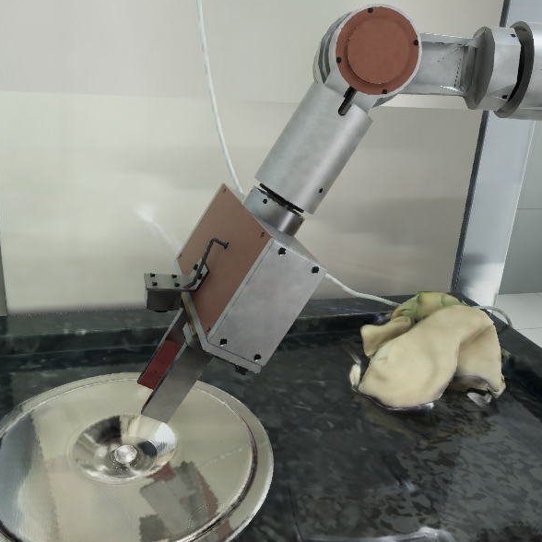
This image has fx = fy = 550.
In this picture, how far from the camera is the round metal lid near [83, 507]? 0.384 m
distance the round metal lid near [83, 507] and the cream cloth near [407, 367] 0.308 m
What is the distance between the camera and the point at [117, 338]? 0.594 m
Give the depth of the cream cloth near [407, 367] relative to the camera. 0.536 m
